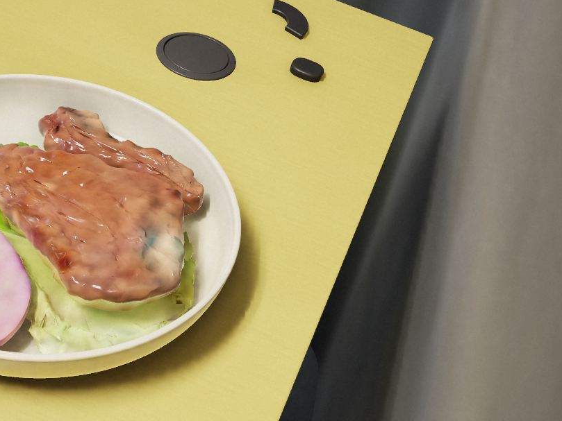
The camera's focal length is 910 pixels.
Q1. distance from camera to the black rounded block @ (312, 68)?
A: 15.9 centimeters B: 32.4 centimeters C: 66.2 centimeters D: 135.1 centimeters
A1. C: 66.2 centimeters

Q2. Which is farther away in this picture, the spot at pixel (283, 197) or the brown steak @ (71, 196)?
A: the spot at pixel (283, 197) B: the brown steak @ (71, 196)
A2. A: the spot at pixel (283, 197)

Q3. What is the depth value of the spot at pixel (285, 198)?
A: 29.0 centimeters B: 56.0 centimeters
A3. B: 56.0 centimeters

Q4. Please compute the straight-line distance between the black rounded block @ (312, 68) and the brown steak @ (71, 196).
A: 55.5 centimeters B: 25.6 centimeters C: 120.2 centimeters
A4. B: 25.6 centimeters

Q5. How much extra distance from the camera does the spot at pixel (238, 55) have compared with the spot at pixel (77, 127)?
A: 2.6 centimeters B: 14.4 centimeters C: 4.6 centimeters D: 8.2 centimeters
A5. B: 14.4 centimeters

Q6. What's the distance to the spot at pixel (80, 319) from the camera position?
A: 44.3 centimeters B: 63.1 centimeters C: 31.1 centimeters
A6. A: 44.3 centimeters

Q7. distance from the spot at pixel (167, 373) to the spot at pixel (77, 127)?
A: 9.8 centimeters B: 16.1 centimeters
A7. B: 16.1 centimeters

